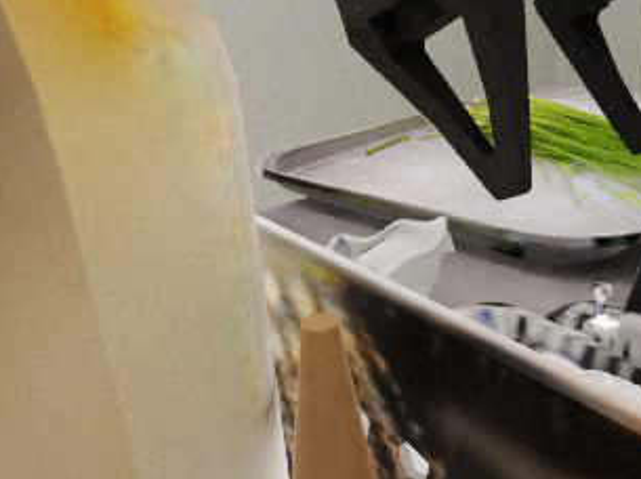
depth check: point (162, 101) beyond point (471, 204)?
no
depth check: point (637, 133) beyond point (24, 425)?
yes
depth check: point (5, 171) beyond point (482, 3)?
no
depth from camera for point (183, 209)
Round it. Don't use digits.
eleven centimetres
